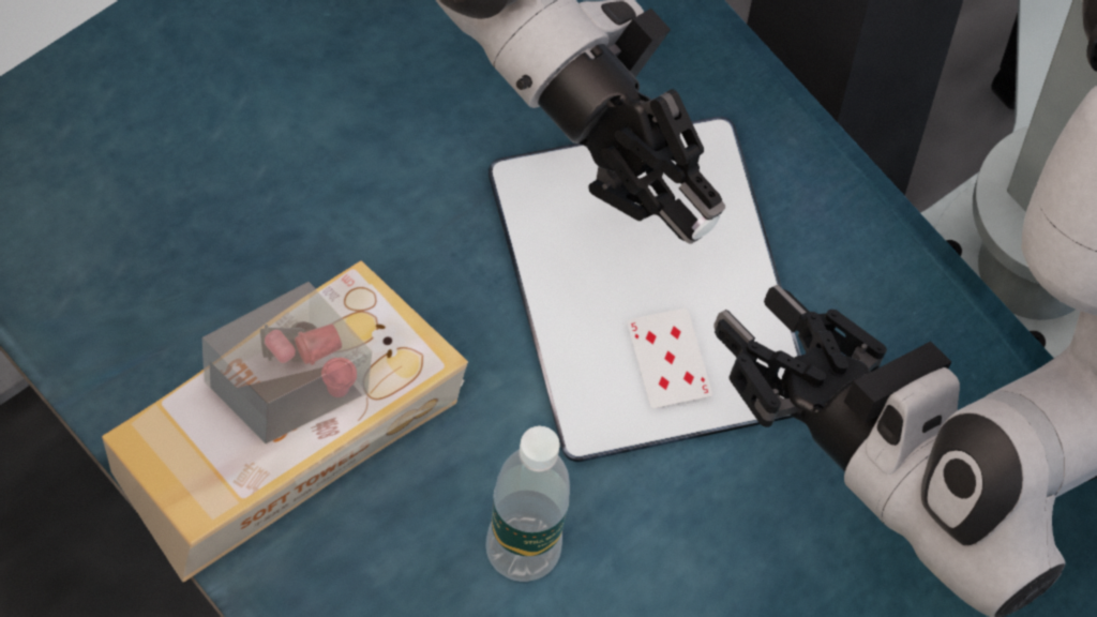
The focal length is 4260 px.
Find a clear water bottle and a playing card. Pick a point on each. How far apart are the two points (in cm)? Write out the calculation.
Clear water bottle: pixel (528, 509), depth ~ 343.3 cm
Playing card: pixel (667, 348), depth ~ 365.6 cm
Offset across the image ~ 17.4 cm
Depth offset = 365.6 - 343.3 = 22.3 cm
Total distance = sqrt(offset across the image**2 + depth offset**2) = sqrt(17.4**2 + 22.3**2) = 28.3 cm
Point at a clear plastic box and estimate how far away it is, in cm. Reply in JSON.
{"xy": [285, 356], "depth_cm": 346.6}
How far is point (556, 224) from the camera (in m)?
3.707
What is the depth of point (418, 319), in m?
3.582
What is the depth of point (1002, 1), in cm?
467.5
